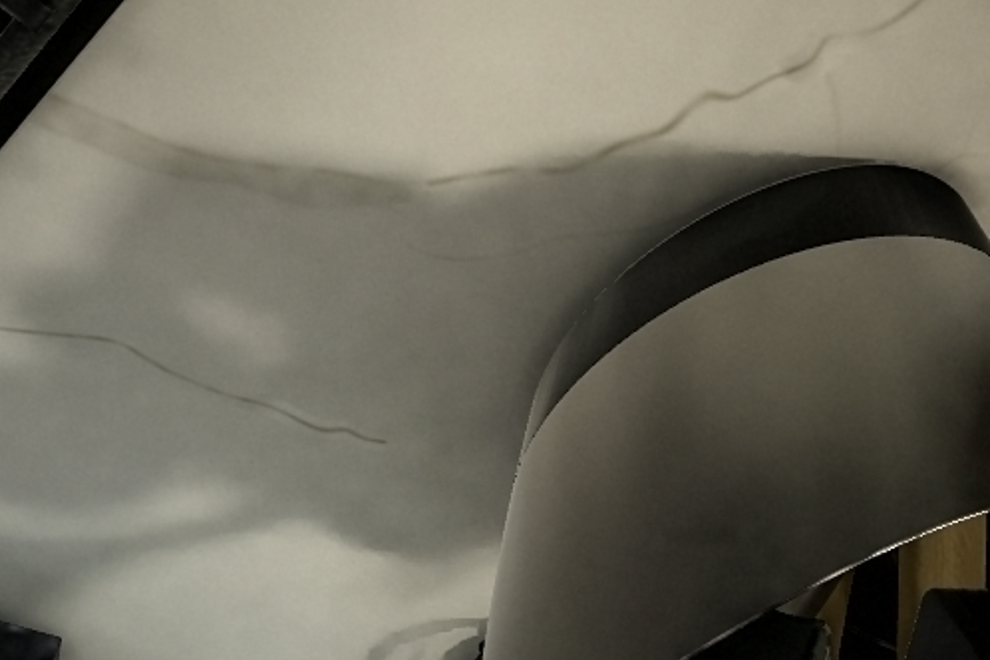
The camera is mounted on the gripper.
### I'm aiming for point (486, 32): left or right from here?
Right.

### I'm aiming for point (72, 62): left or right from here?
Left.

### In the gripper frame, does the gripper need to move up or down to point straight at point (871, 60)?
Down.

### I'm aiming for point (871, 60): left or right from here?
Right.

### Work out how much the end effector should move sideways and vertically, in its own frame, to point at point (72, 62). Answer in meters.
Left: 0.091 m; down: 0.025 m.

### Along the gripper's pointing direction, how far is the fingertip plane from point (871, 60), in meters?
0.234 m.

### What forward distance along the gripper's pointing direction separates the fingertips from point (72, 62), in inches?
10.9 in.

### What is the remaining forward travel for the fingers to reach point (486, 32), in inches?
9.9 in.

